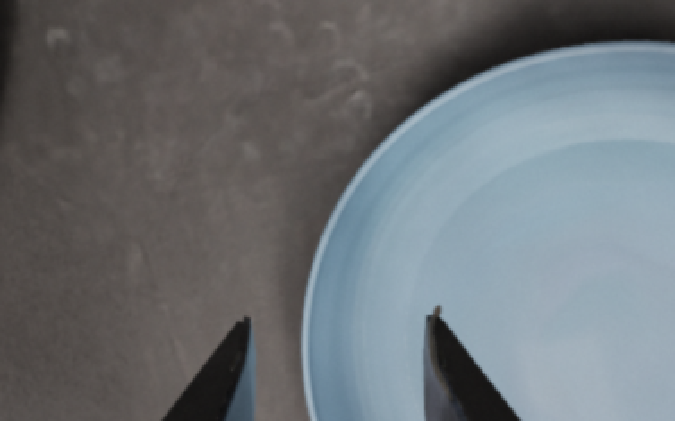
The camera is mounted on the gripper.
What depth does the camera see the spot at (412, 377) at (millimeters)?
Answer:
280 millimeters
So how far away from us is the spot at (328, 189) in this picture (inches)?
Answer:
11.3 inches
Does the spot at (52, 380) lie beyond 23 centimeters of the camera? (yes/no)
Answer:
Yes
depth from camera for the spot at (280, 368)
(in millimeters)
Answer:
310 millimeters
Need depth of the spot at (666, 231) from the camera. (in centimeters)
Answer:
23.5 centimeters
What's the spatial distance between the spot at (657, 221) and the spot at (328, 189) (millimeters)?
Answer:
109 millimeters
